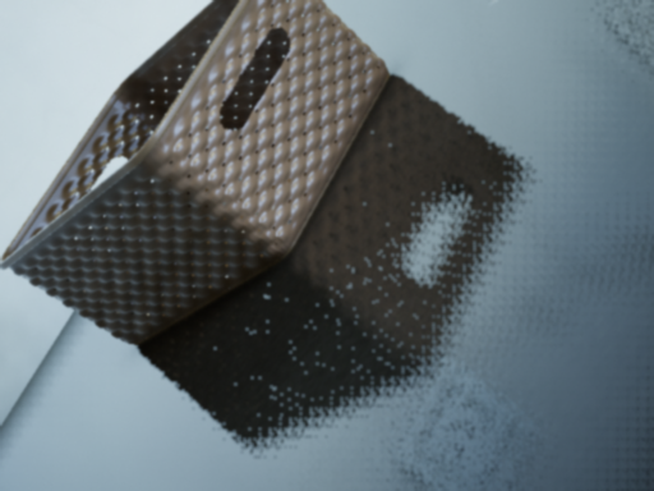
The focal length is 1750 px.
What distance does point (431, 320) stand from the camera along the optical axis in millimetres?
742

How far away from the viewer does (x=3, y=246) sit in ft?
4.639

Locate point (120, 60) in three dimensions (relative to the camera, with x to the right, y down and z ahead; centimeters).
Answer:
(-18.1, -16.2, 152.9)

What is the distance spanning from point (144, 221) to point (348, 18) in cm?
33.6

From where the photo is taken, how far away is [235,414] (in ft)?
2.892

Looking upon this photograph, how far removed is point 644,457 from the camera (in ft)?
1.708

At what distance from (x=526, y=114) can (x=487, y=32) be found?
0.156m

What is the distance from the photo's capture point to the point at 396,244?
0.847m

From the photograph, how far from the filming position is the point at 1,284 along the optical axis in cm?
140.3

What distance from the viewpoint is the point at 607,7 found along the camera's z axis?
2.693 ft

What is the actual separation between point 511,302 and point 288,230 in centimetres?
33.2

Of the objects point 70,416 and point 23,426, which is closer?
point 70,416

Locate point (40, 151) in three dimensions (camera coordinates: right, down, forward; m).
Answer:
(-0.240, -0.078, 1.459)

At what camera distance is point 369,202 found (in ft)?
3.059

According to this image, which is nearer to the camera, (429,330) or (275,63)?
(429,330)

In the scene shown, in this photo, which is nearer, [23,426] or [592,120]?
[592,120]

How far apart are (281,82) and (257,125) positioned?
0.035 meters
